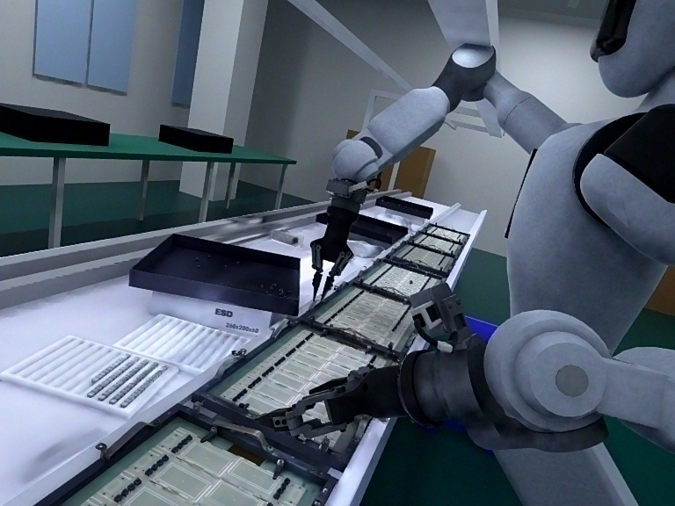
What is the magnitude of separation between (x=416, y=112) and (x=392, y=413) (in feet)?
2.287

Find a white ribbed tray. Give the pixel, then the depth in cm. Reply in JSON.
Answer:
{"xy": [102, 372], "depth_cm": 73.9}

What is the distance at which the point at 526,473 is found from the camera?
0.697 meters

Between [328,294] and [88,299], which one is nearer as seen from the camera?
[88,299]

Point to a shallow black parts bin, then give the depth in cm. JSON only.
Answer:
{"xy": [160, 271], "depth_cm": 106.7}

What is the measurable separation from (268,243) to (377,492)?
0.972 metres

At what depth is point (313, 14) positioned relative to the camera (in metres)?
1.144

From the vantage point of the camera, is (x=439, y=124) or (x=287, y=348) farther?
(x=439, y=124)

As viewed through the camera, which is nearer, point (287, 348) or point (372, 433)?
point (372, 433)

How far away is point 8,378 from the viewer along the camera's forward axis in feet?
2.248

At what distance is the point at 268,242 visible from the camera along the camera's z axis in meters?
1.761

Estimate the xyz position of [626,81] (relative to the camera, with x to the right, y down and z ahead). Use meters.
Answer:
(0.393, -0.234, 0.615)

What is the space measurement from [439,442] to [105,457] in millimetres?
1669

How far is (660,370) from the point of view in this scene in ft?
1.075

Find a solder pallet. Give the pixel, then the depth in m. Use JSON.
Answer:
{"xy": [154, 430], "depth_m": 0.572}

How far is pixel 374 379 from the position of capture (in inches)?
17.31

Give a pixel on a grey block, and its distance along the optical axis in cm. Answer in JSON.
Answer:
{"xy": [297, 241], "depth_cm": 179.2}

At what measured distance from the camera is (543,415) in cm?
33.2

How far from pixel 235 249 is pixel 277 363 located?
55.3 cm

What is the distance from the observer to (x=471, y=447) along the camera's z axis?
6.322ft

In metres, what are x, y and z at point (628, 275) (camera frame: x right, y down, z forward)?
(0.363, 0.028, 0.562)
